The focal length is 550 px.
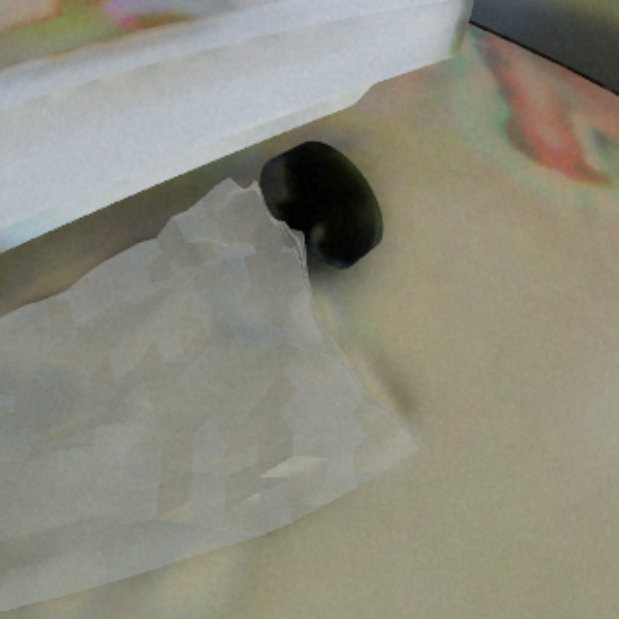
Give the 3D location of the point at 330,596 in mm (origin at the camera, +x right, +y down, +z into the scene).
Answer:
(5, 58, 101)

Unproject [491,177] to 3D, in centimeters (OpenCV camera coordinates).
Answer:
(7.6, -5.3, 21.5)

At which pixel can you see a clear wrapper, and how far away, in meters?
[181,342], 0.132 meters

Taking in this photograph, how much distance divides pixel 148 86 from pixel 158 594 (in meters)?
0.09

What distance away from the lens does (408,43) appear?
0.13m

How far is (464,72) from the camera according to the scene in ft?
0.96

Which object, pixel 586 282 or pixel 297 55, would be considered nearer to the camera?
pixel 297 55

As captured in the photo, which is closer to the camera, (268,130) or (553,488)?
(553,488)

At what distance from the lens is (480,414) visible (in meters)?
0.14

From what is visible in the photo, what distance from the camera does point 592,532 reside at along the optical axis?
11.5 cm

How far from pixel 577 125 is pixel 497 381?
0.20 meters

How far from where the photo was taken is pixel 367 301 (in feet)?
0.52

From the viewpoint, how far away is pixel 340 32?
4.24 inches

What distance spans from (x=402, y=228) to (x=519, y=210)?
0.06m

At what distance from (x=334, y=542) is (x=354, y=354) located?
5.1cm

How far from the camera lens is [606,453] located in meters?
0.13

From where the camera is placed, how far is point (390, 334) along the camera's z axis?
0.15 meters

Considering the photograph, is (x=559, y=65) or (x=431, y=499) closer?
(x=431, y=499)
